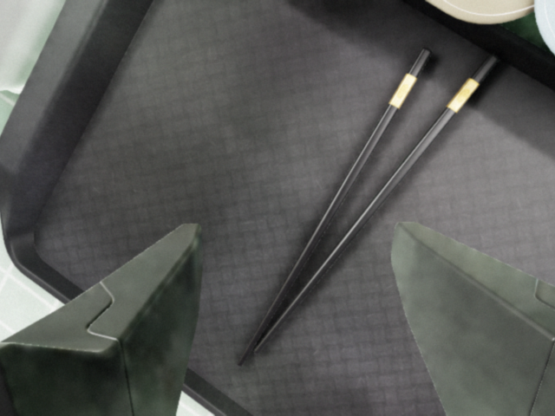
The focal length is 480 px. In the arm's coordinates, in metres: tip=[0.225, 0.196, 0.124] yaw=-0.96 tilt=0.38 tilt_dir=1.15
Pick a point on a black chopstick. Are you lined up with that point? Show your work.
Black chopstick: pixel (406, 165)
Going straight down, the gripper lands at: (331, 181)
Error right in the picture ≈ 0.044 m
Error up in the picture ≈ 0.011 m
Picture right, in the arm's axes = (cos(yaw), sin(yaw)) = (cos(-0.96), sin(-0.96)) = (0.574, -0.819)
Picture up, in the arm's axes = (-sin(yaw), cos(yaw)) = (0.819, 0.574)
Move = error right * picture right + error up * picture up = 0.044 * (0.574, -0.819) + 0.011 * (0.819, 0.574) = (0.034, -0.030) m
Target = tip + move = (0.225, 0.196) + (0.034, -0.030) = (0.259, 0.166) m
Distance to move = sqrt(0.034^2 + (-0.030)^2) = 0.045 m
Lined up (within 0.02 m)? 0.045 >= 0.02, so no
